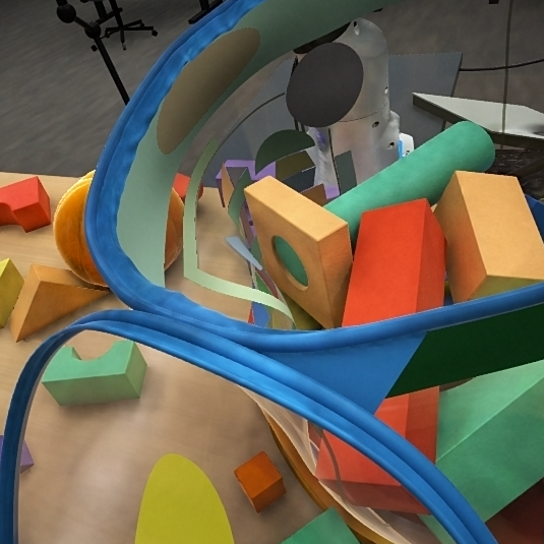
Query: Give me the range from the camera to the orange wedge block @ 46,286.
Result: About 0.501 m
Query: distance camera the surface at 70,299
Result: About 0.523 m
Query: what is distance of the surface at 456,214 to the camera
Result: About 0.285 m
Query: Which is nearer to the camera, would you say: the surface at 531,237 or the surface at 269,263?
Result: The surface at 531,237
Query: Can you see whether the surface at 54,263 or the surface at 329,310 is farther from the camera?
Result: The surface at 54,263
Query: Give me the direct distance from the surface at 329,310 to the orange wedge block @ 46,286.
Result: About 0.336 m
